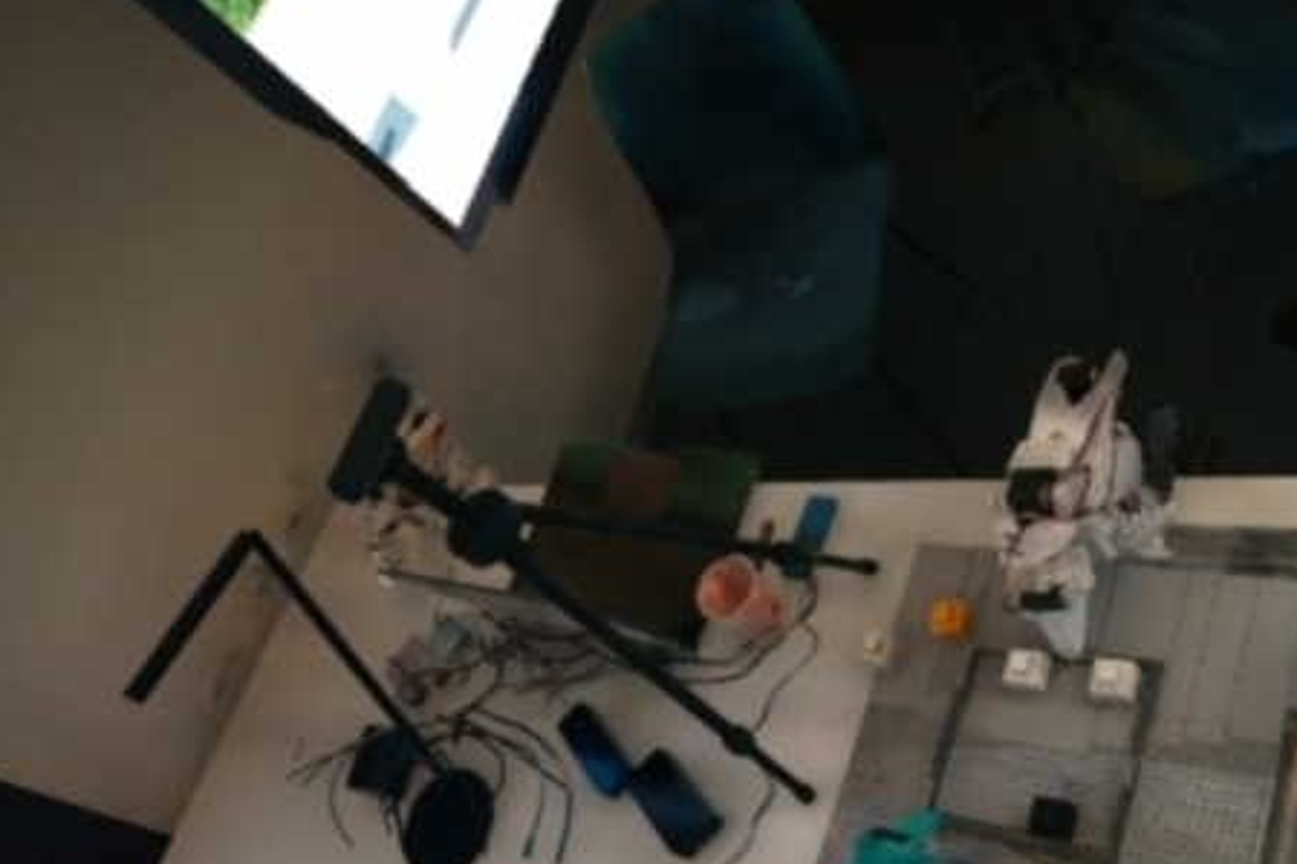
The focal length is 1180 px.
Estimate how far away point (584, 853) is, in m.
1.313
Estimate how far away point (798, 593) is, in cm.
130.1
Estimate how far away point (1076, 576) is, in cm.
99.8
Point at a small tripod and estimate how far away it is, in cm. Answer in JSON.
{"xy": [483, 515], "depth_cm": 92.0}
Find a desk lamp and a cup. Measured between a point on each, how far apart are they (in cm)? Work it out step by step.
Desk lamp: pixel (449, 819), depth ≈ 144.5 cm
Cup: pixel (732, 602), depth ≈ 131.8 cm
Difference across the image ≈ 43.2 cm
Depth difference = 144.5 - 131.8 = 12.7 cm
Straight-line distance = √(difference across the image² + depth difference²) = √(43.2² + 12.7²) = 45.0 cm
